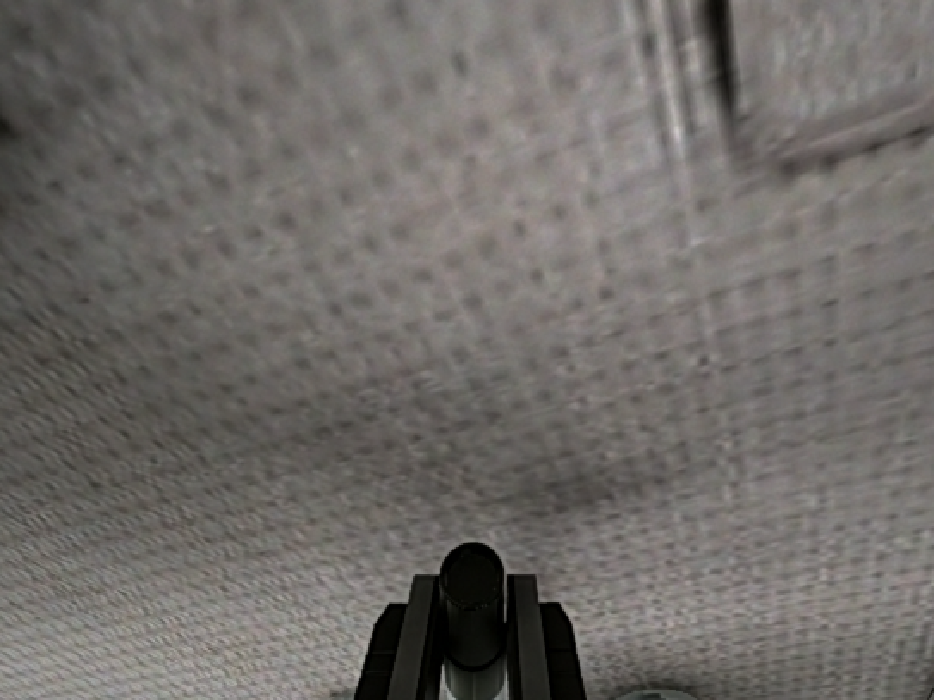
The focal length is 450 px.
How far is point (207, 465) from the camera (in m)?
0.135
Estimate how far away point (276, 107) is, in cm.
8.4
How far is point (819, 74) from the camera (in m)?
0.081
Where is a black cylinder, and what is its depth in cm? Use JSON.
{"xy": [473, 614], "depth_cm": 8.9}
